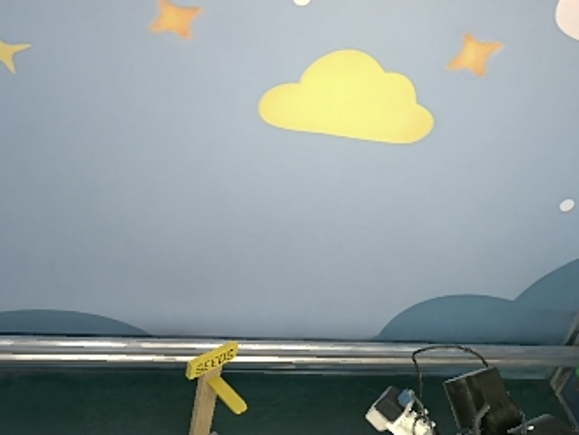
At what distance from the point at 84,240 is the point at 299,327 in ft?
1.276

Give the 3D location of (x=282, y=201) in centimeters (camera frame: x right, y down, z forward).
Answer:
(-0.6, -2.3, 107.5)

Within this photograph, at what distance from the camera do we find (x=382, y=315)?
1246mm

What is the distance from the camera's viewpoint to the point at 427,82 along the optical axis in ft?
3.220

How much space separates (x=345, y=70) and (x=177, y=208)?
0.321 metres

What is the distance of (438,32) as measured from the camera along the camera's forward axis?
93.3 centimetres

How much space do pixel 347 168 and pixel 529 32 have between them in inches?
12.69

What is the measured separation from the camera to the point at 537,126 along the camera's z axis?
41.60 inches

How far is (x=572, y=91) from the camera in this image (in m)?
1.023

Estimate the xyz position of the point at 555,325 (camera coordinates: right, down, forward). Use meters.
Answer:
(0.529, 0.215, 1.330)

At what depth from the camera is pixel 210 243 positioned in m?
1.104

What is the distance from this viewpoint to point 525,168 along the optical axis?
3.627 ft

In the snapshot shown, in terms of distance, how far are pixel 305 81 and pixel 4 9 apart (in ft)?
1.196

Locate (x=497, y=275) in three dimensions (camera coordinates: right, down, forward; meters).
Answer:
(0.381, 0.105, 1.236)

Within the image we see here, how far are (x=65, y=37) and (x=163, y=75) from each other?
0.395 ft

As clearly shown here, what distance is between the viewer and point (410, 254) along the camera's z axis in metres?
1.174

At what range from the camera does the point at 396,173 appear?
3.522 ft
